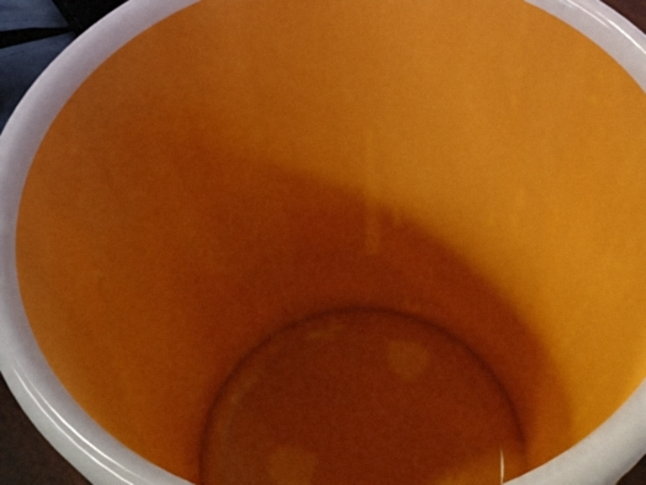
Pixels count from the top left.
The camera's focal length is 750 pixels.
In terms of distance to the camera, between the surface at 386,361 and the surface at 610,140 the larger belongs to the surface at 386,361.
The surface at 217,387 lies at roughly 0.181 metres from the camera.
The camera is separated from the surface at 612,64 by 0.098 metres.
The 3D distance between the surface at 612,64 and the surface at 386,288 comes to 0.098 metres.
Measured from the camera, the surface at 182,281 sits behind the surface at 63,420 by 0.077 metres.
